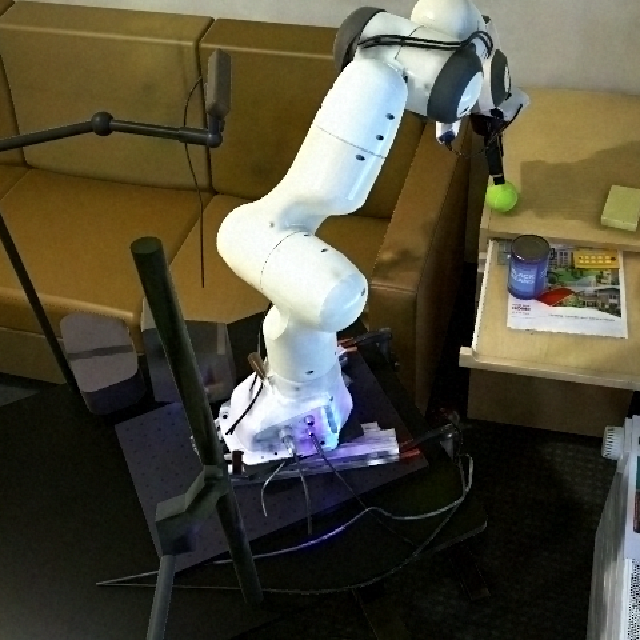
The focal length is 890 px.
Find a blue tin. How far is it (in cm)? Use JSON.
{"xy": [526, 272], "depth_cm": 171.7}
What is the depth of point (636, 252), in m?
1.849
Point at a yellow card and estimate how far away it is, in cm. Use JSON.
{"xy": [582, 256], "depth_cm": 184.0}
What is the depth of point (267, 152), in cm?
234.3
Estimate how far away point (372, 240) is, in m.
2.291
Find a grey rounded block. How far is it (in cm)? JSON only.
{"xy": [92, 356], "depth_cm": 157.2}
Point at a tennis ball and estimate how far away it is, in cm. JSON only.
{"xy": [498, 202], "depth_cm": 186.8}
